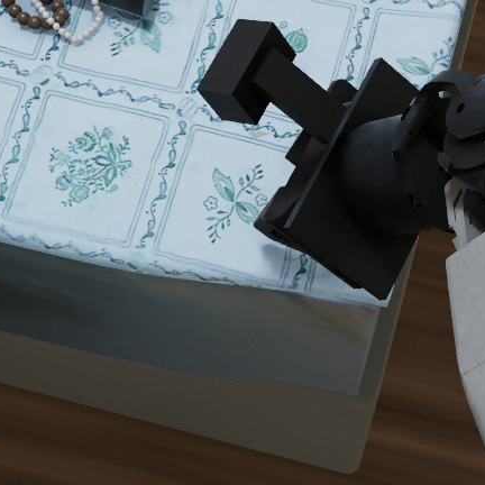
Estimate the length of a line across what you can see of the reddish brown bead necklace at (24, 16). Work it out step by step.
Real size: about 3.4 cm
Edge pixels: (2, 4), (49, 30)
Size in pixels = sqrt((49 - 2)^2 + (30 - 4)^2) = 54 px
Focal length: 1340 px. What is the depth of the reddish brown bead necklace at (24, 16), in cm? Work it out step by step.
Depth = focal length * real size / size in pixels = 1340 * 3.4 / 54 = 84.4 cm
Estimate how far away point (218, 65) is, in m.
0.619
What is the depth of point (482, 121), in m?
0.539
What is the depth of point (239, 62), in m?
0.614
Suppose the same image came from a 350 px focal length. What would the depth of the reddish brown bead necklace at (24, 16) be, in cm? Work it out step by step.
Depth = focal length * real size / size in pixels = 350 * 3.4 / 54 = 22.0 cm
